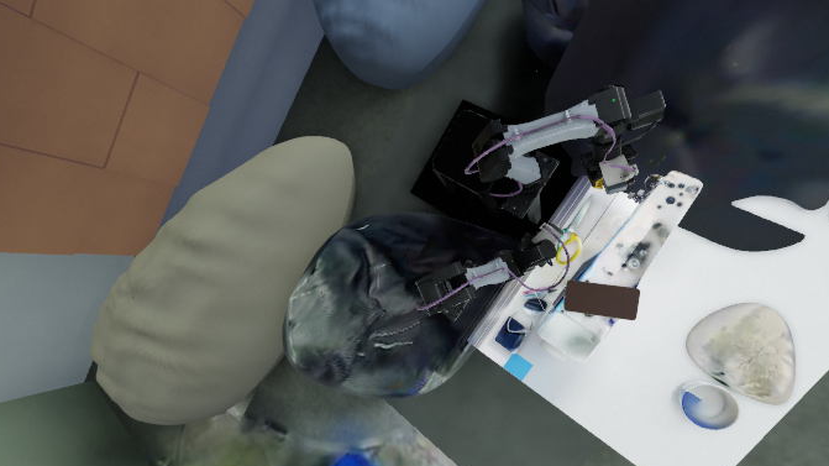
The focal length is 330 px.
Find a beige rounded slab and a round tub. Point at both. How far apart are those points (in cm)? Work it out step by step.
Beige rounded slab: at (735, 334), depth: about 87.2 cm
Round tub: at (719, 408), depth: about 91.1 cm
Offset across the image: about 21.0 cm
Depth offset = 91.1 - 87.2 = 3.9 cm
Distance = sqrt(offset across the image^2 + depth offset^2) = sqrt(21.0^2 + 3.9^2) = 21.4 cm
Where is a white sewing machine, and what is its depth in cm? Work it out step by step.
Location: (624, 242)
Edge pixels: (554, 346), (678, 171)
Size in pixels = sqrt((678 - 554)^2 + (346 - 171)^2) = 214 px
Real size: about 49.9 cm
Depth = focal length * real size / size in pixels = 330 * 49.9 / 214 = 76.9 cm
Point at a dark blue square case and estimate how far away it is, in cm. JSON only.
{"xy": [514, 339], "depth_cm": 111.2}
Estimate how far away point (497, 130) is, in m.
0.70
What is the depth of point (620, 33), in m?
1.09
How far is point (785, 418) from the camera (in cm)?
140.7
